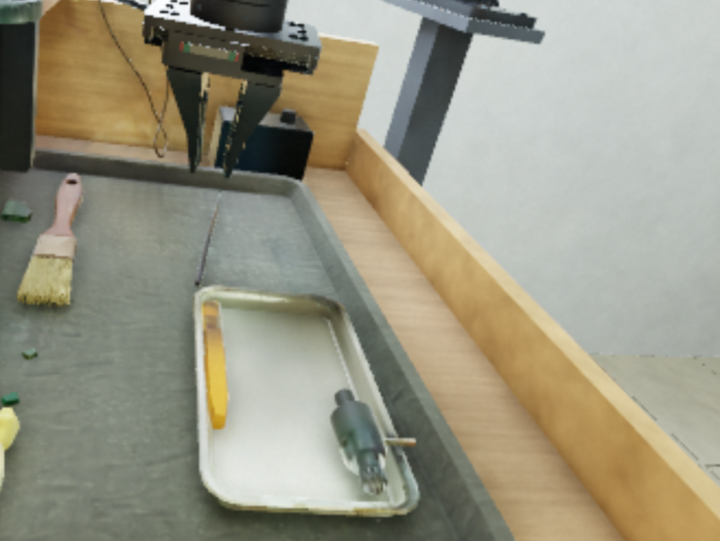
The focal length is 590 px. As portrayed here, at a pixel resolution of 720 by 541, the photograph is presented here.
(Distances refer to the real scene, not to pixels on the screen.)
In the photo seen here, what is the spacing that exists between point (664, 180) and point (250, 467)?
65.77 inches

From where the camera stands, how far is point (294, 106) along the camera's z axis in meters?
0.584

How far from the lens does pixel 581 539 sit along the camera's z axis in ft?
0.997

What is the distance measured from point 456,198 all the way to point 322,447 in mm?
1251

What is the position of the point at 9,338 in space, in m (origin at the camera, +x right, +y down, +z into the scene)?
(-0.182, 0.036, 0.282)

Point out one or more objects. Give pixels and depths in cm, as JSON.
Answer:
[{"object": "utility knife", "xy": [213, 380], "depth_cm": 29.0}, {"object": "brush", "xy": [60, 261], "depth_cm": 33.7}]

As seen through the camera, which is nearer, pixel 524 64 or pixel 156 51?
pixel 156 51

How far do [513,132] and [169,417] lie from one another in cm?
130.5

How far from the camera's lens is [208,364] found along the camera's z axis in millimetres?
298

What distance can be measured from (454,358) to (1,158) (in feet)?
0.939

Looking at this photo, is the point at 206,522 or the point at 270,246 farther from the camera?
the point at 270,246

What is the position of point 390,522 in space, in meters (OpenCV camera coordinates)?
(0.009, 0.105, 0.271)

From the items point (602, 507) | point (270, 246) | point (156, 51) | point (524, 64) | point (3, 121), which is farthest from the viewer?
point (524, 64)

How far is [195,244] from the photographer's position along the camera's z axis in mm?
418

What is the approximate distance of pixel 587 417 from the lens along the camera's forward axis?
1.096 feet

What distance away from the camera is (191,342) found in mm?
326

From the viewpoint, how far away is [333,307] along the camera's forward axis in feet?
1.247

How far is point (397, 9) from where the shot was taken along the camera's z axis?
1.179 meters
